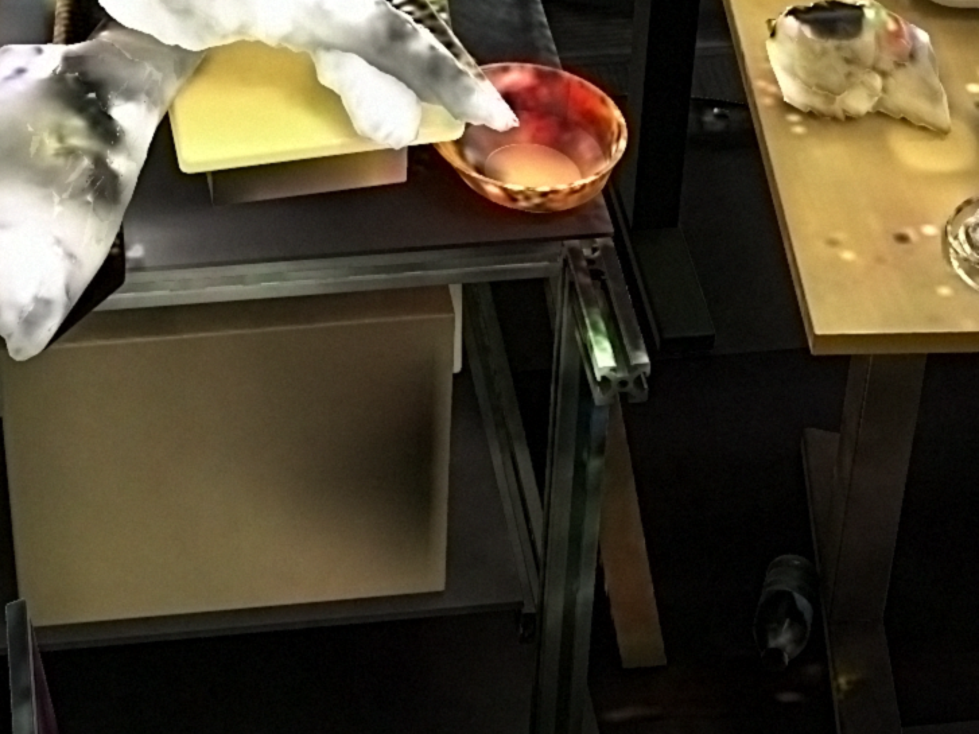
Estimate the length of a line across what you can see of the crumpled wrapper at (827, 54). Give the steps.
Real size ≈ 16.1 cm
Edge pixels: (766, 46), (938, 71)
Size in pixels = √((938 - 766)² + (71 - 46)²) = 174 px
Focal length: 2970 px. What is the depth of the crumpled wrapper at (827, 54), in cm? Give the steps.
Distance from the camera = focal length × real size / size in pixels = 2970 × 16.1 / 174 = 274.8 cm
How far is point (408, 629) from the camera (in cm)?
329.1
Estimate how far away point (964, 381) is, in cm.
359.8
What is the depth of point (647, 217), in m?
3.763
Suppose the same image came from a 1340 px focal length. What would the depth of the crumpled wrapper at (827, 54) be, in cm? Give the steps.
Distance from the camera = focal length × real size / size in pixels = 1340 × 16.1 / 174 = 124.0 cm
